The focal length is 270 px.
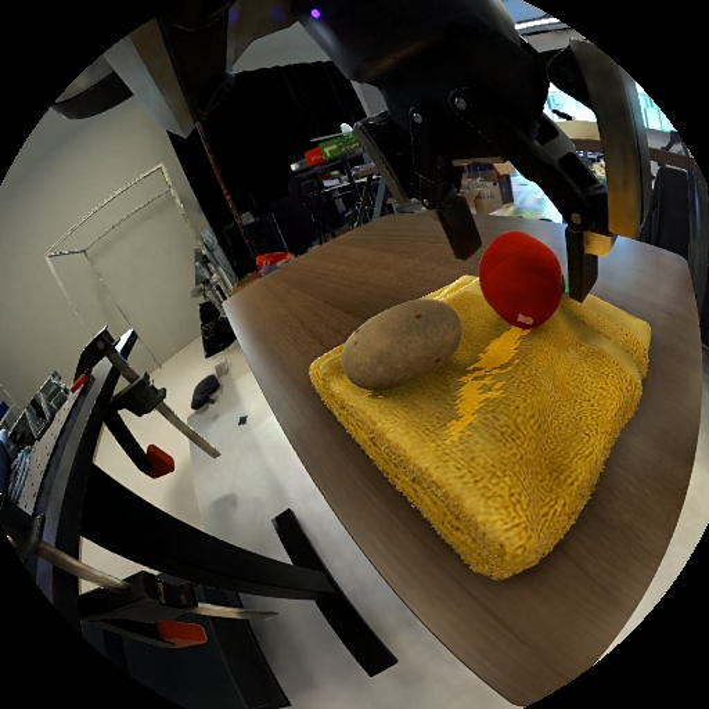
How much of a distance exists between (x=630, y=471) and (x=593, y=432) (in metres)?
0.032

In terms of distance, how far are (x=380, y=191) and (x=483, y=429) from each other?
67.9 centimetres

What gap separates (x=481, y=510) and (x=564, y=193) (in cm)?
10.6

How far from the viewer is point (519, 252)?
0.108 meters

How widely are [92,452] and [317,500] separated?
0.826 meters

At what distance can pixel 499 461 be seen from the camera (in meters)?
0.074

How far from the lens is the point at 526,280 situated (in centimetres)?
10.7

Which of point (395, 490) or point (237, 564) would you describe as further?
point (237, 564)

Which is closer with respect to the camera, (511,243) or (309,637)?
(511,243)

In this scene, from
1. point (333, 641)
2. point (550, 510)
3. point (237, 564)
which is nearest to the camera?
point (550, 510)

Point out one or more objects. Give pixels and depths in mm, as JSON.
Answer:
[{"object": "tan potato toy", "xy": [387, 339], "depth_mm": 112}, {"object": "red tomato plush", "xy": [529, 267], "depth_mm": 106}]

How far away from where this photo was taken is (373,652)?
35.7 centimetres

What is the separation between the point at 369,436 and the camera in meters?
0.133

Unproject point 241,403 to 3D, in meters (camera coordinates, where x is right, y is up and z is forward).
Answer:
(-0.633, -0.276, 1.410)

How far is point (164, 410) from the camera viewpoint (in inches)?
11.87

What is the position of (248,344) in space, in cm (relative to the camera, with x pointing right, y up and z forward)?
(-12.0, 1.2, 29.1)

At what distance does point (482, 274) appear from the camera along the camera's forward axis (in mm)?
130

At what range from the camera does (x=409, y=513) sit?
10.4 cm
